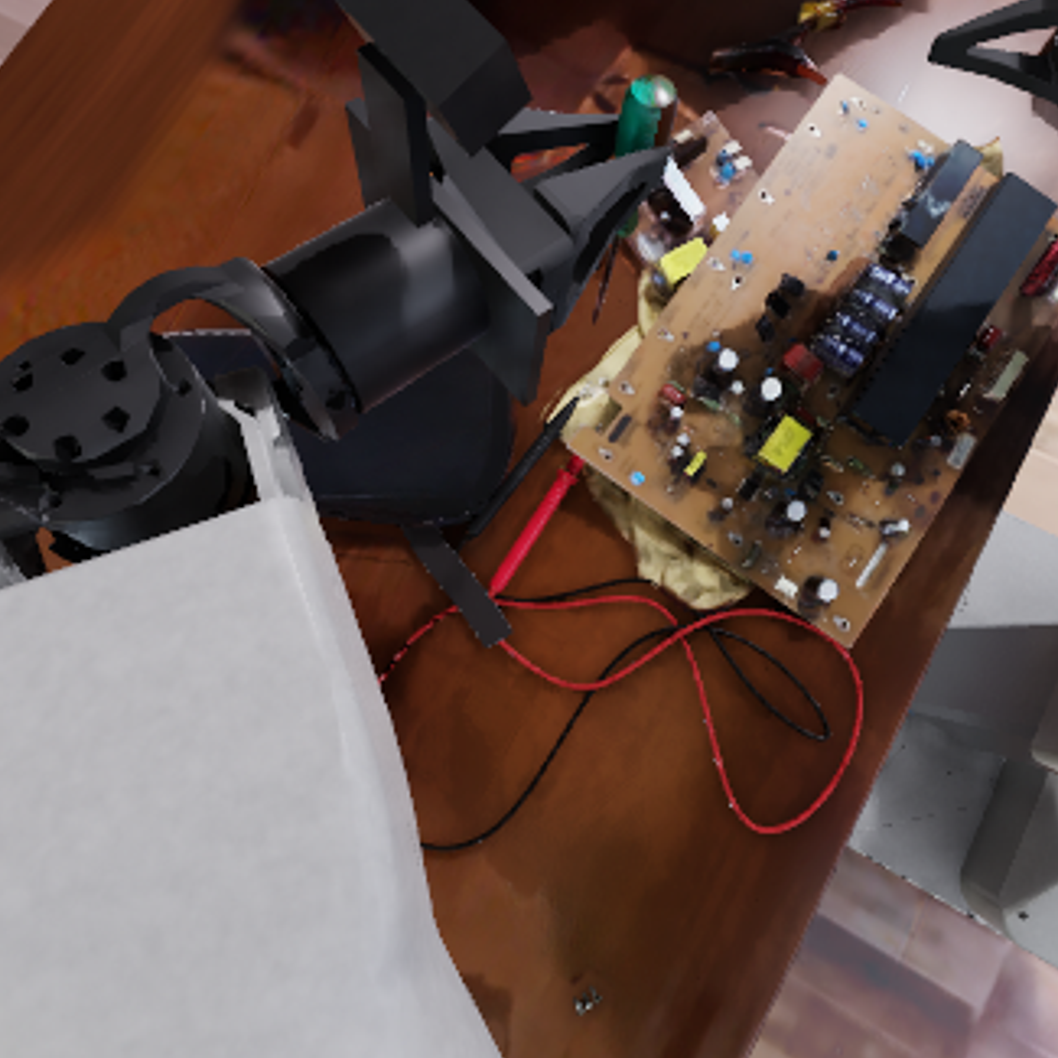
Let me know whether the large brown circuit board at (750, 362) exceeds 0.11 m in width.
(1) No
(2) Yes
2
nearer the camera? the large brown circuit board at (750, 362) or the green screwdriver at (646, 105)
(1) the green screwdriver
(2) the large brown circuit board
1
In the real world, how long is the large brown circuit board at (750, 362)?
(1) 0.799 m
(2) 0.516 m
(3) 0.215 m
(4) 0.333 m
4
